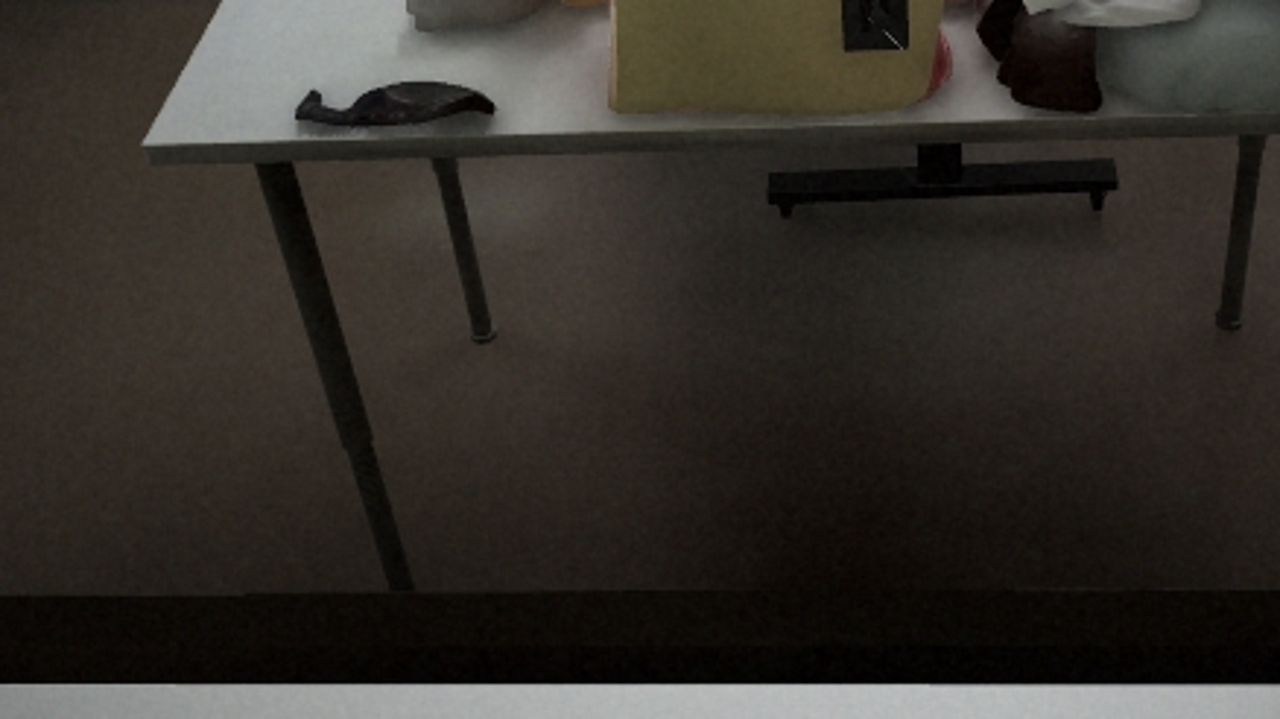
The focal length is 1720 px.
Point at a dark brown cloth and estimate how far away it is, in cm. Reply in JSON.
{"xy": [1050, 51], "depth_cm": 184.0}
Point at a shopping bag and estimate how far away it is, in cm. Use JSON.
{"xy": [726, 7], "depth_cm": 184.9}
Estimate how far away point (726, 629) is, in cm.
243.5
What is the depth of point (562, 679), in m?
2.451
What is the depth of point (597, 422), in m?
2.856
